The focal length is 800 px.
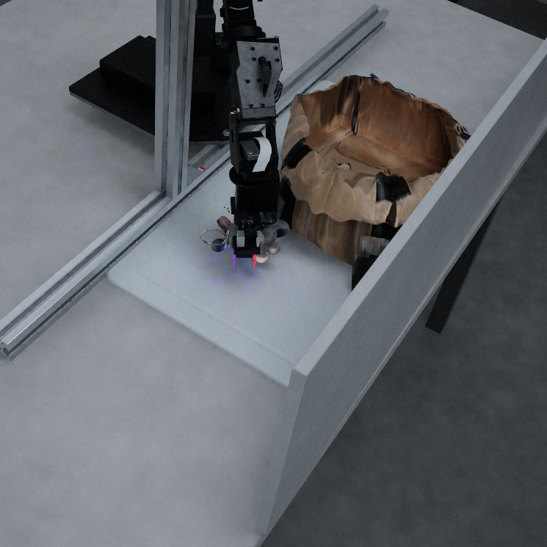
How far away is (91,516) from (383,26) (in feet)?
3.254

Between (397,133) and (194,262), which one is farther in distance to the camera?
(397,133)

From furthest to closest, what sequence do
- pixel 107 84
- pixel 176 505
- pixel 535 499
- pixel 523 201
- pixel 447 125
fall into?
pixel 523 201
pixel 535 499
pixel 107 84
pixel 447 125
pixel 176 505

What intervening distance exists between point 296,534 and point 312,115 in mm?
841

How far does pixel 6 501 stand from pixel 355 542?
0.938 m

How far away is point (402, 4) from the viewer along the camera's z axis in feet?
4.816

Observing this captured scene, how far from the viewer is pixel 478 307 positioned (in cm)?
198.7

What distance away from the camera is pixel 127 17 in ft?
4.355

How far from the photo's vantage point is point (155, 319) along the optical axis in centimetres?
91.5

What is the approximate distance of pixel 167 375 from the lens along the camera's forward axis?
866 mm

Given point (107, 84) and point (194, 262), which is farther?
point (107, 84)

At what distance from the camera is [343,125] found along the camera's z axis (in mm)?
1184

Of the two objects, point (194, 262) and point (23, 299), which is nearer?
point (23, 299)

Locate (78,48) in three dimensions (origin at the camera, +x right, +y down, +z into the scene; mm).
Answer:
(-304, -350, 1252)

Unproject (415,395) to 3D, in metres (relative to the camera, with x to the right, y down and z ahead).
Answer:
(0.315, 0.271, 1.786)

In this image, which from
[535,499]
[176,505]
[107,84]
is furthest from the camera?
[535,499]

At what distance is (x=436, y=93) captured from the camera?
1287mm

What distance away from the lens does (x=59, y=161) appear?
1.074m

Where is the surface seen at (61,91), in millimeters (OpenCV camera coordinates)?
(-310, -266, 1175)

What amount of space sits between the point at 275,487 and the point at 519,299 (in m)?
1.472

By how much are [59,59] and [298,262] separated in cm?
52.9

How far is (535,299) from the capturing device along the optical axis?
6.651ft

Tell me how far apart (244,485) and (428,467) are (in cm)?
96.5
